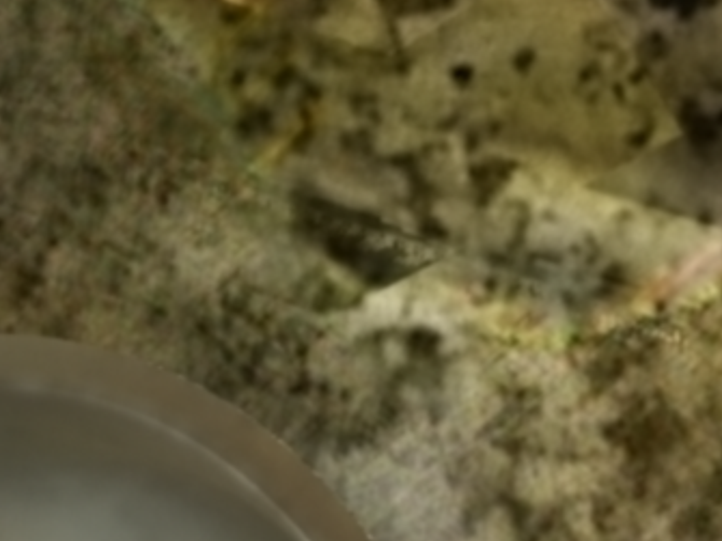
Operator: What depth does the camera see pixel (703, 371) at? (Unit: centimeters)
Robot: It's 21.6 cm away.
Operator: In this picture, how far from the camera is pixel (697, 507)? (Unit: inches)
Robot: Depth: 8.4 in.
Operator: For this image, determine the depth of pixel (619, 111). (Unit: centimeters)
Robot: 22.8 cm or so.
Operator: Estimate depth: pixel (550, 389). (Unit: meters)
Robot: About 0.223 m from the camera.
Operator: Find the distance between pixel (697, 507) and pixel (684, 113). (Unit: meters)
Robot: Looks like 0.060 m.
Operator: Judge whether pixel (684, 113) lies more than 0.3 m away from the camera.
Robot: No
